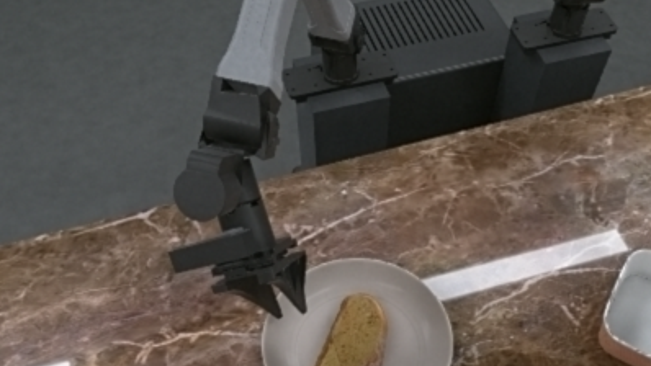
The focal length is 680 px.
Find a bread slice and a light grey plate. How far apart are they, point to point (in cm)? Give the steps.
Bread slice: at (360, 329), depth ~ 89.6 cm
Light grey plate: at (293, 347), depth ~ 91.0 cm
Gap in the image plane ~ 9.4 cm
Depth gap = 91.0 - 89.6 = 1.4 cm
Distance = sqrt(gap in the image plane**2 + depth gap**2) = sqrt(9.4**2 + 1.4**2) = 9.5 cm
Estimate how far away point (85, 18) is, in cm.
237.4
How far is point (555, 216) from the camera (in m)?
1.055
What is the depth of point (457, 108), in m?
1.472
